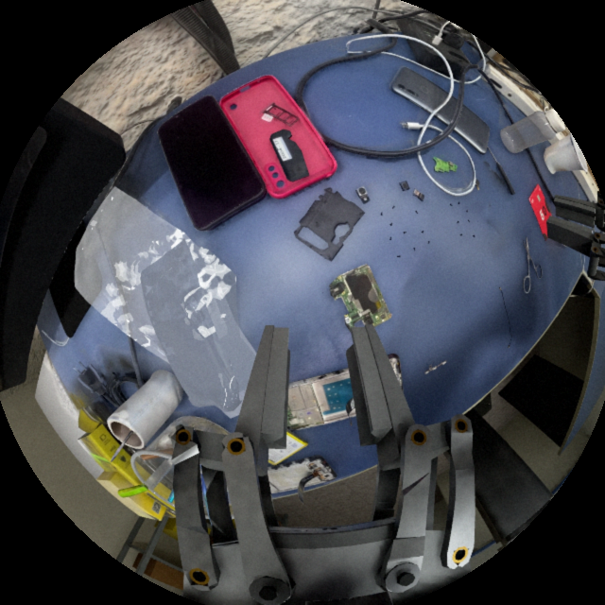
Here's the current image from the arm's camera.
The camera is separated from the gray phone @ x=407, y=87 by 0.16 m.
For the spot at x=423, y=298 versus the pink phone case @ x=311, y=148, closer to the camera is the pink phone case @ x=311, y=148.
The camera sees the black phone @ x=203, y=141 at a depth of 0.17 m.
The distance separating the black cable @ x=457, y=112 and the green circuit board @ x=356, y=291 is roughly 0.24 m.
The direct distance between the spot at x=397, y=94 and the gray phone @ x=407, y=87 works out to 0.02 m.
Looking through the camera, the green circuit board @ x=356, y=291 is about 0.21 m away.
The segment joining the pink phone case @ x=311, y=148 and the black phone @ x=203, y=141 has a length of 0.11 m.
